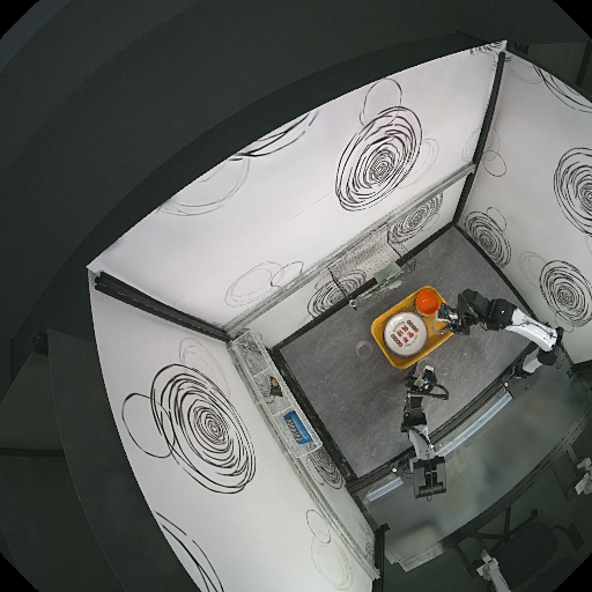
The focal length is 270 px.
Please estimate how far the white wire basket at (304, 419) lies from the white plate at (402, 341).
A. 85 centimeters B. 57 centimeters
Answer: B
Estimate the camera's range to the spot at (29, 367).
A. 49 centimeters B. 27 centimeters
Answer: A
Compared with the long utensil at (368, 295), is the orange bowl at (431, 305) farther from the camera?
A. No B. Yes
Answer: B
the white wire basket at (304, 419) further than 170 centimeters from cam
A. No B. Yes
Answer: A
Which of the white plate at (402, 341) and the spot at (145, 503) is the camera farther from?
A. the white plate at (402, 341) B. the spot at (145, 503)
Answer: A
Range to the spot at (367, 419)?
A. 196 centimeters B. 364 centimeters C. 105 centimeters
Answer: C
